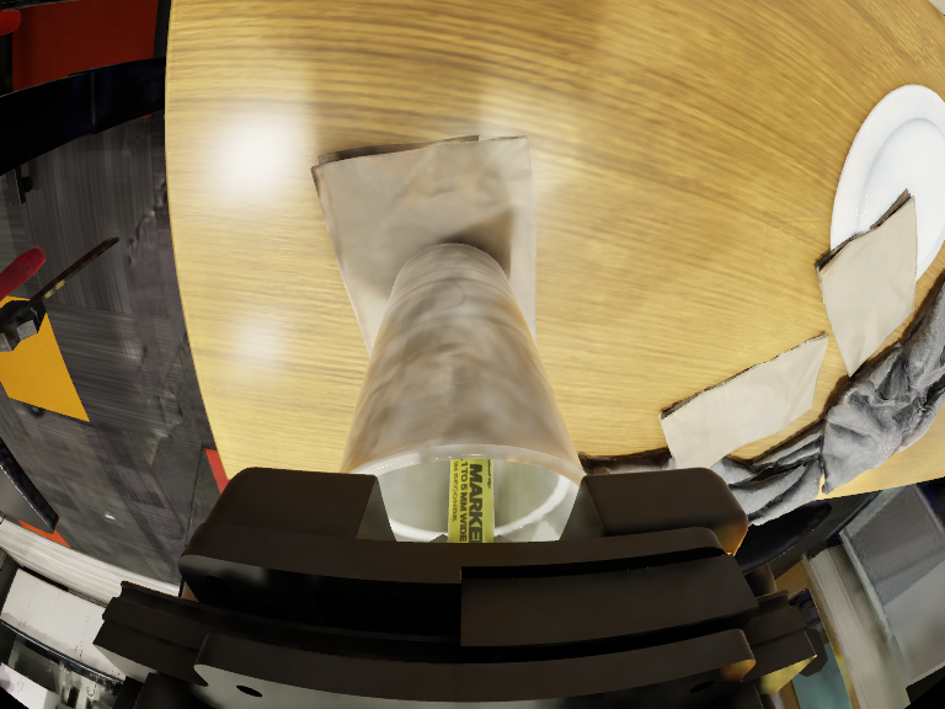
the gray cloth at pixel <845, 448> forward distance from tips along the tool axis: 0.14 m
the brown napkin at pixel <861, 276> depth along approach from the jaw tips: 0.13 m
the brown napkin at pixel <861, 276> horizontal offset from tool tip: right by 0.30 m
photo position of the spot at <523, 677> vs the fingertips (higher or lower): lower
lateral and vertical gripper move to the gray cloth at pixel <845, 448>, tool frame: right by 0.38 m and down by 0.10 m
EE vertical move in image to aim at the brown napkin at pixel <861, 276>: up
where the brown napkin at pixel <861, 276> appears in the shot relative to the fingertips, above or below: above
